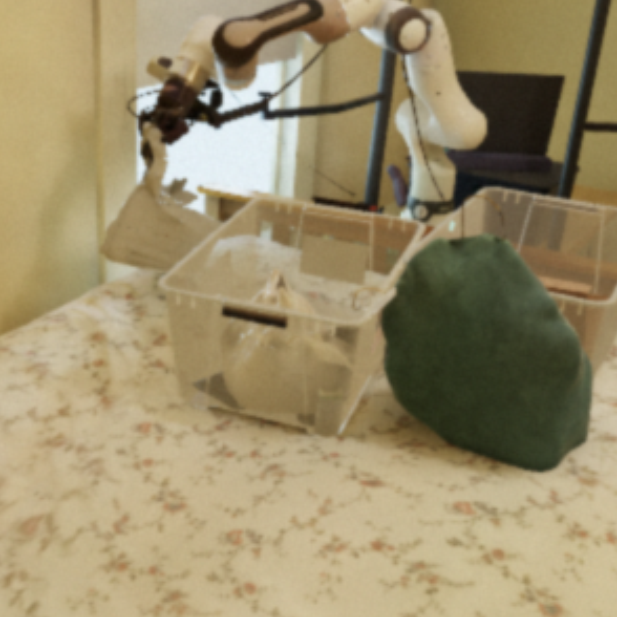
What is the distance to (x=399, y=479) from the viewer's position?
148.0 centimetres

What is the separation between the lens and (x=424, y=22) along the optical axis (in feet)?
6.794

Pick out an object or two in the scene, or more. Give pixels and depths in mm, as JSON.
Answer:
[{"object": "grey bag", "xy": [133, 236], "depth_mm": 1922}, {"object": "dark green bag", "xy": [504, 395], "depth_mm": 1500}]

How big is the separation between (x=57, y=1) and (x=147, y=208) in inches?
20.69

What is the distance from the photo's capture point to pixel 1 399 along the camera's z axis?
156.2 cm

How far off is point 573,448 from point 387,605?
1.770ft

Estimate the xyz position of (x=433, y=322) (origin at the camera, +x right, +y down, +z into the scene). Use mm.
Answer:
(206, 24, 1536)

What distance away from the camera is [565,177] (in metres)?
2.451

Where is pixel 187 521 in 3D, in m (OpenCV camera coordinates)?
(-0.185, 0.326, 1.353)

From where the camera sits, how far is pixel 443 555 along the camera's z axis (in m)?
1.298

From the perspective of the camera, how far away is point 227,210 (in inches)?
101.59

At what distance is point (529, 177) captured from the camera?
8.732 feet

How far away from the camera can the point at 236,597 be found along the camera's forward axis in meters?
1.204
